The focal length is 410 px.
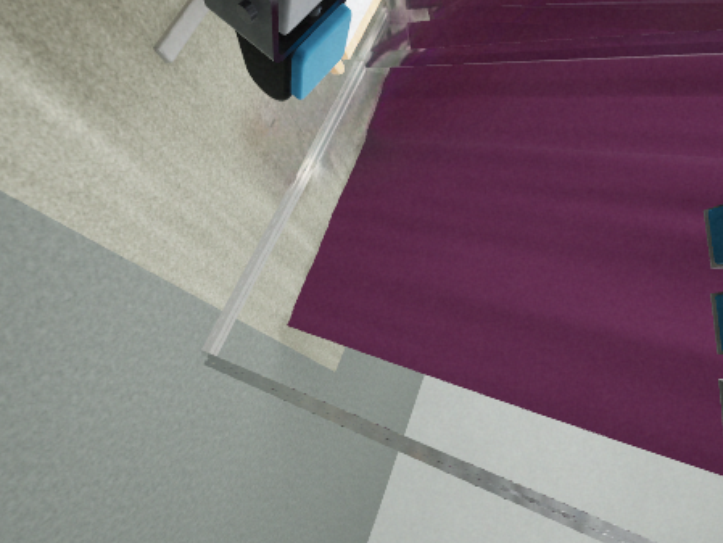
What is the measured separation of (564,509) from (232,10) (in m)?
1.05

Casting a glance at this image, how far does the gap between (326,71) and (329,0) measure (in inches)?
0.75

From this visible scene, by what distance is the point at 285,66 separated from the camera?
0.10 metres

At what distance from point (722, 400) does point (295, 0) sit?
19.9cm

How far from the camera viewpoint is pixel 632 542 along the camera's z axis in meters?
0.79

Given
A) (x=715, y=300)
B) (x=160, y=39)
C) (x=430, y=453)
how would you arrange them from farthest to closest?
(x=160, y=39) → (x=430, y=453) → (x=715, y=300)

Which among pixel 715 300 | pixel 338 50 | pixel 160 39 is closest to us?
pixel 338 50

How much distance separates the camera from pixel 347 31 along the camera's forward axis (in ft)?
0.36

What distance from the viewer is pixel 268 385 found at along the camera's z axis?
1.26 m

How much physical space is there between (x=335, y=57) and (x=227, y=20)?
0.108 feet

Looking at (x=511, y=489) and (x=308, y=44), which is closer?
(x=308, y=44)

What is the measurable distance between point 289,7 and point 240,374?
1.34 meters

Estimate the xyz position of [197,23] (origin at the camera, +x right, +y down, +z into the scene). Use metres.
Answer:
(-0.453, -0.684, 1.144)

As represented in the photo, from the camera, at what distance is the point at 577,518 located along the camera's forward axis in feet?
2.74

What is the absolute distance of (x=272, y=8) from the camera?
7.8cm

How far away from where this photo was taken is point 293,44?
95mm

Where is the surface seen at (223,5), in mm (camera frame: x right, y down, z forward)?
(-29, -56, 87)

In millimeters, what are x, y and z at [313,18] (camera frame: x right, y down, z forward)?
(-11, -59, 97)

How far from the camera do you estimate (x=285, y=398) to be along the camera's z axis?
1.21 metres

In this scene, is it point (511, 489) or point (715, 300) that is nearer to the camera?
point (715, 300)

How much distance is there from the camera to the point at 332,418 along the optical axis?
1.13m

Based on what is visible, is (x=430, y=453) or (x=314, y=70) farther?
(x=430, y=453)

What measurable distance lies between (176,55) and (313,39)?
1.24 meters
